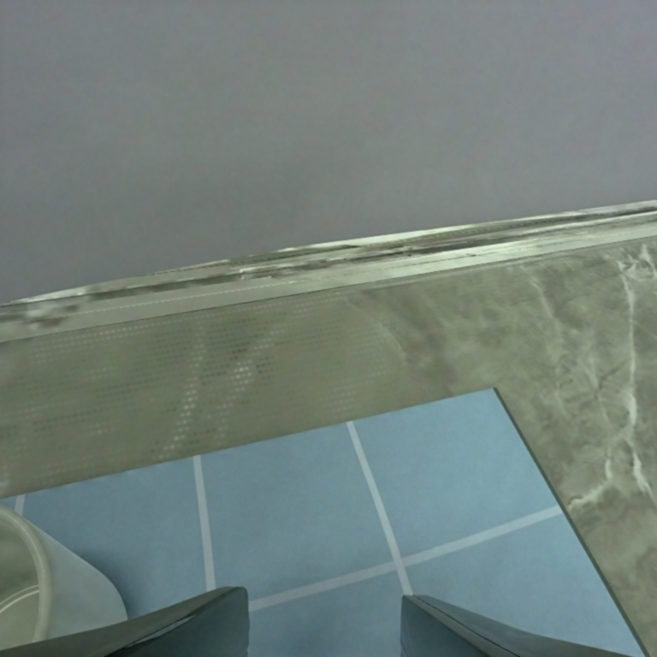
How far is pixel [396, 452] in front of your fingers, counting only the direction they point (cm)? 14.6 cm
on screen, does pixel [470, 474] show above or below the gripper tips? above
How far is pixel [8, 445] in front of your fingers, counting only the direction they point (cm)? 13.9 cm
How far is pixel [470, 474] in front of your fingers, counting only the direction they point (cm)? 13.8 cm
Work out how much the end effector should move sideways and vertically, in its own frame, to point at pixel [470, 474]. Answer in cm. right 7.5 cm, down 7.5 cm
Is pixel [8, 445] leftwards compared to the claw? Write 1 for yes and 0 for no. 1
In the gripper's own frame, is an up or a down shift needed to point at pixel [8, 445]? down
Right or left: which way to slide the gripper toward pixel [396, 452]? right
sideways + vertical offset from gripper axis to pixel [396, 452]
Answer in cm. right 3.8 cm, down 6.7 cm
